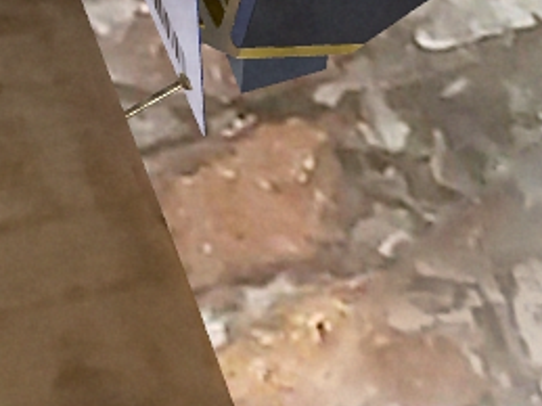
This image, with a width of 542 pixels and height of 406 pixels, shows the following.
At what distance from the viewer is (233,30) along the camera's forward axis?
0.81 m

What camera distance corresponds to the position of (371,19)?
81.5 centimetres

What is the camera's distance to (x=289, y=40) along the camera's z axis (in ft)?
2.65

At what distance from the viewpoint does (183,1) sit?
31.90 inches

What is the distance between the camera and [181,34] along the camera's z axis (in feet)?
2.72
